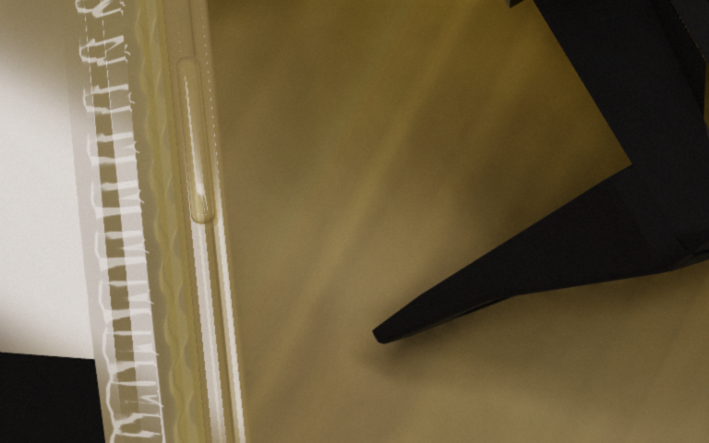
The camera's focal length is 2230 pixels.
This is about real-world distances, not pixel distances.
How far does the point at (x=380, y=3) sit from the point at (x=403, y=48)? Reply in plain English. It comes to 1.2 centimeters.
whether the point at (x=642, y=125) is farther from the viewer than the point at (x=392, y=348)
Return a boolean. false
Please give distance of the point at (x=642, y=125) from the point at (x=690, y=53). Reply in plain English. About 1.6 centimeters apart.
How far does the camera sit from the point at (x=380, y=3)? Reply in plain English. I'd estimate 49.5 centimeters.
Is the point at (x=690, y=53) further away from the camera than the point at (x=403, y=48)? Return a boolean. false
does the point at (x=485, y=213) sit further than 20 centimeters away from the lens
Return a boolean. true
